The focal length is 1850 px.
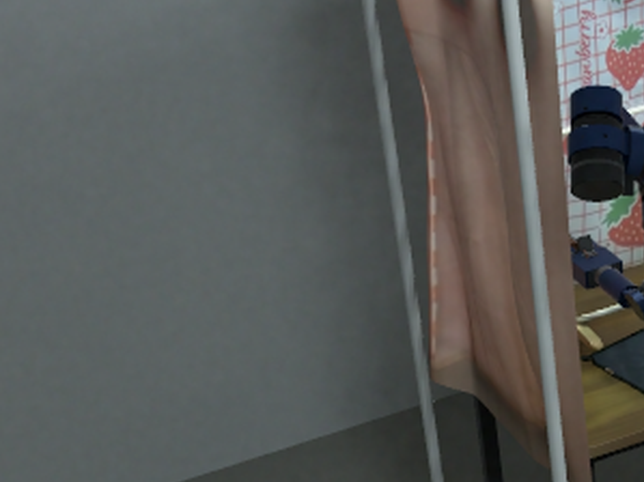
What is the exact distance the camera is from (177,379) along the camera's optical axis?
4.791m

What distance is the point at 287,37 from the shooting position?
4.539 meters

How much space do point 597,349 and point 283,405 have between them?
1.384 metres

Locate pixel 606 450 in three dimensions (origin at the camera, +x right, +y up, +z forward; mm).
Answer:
(533, -393, 3438)

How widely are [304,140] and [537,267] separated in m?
1.609

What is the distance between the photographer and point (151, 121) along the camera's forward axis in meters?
4.503

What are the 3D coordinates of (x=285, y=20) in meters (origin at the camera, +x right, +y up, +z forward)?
(-0.088, 0.533, 4.521)

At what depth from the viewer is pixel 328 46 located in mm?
4584

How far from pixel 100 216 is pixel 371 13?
1178mm

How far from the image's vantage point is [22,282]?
4.547m

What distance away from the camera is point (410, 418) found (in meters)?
5.019

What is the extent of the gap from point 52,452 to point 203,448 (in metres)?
0.404

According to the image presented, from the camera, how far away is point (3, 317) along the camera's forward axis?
4.564 metres

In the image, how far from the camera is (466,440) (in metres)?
4.879

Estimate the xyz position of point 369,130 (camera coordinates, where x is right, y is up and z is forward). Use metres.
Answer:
(0.120, 0.281, 4.707)

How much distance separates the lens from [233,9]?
4467 mm
